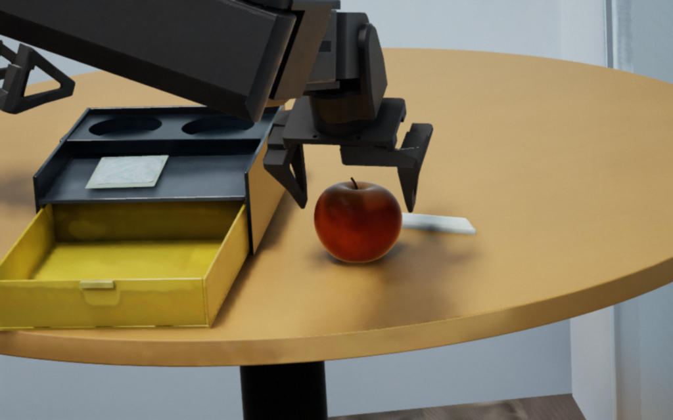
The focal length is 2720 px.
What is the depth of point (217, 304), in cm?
238.8
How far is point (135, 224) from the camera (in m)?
2.574
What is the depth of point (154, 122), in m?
2.736
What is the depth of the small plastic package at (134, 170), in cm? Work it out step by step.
True size: about 6.6 cm
Edges: (93, 172), (161, 170)
Size in pixels = sqrt((161 - 93)^2 + (172 - 170)^2) = 68 px
Distance from the camera = focal length * true size / size in pixels = 2720 * 6.6 / 68 = 264.0 cm
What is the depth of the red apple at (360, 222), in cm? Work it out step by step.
True size: about 8.1 cm
Edges: (314, 210), (400, 233)
Size in pixels = sqrt((400 - 314)^2 + (233 - 210)^2) = 89 px
Distance from the camera = focal length * true size / size in pixels = 2720 * 8.1 / 89 = 247.6 cm
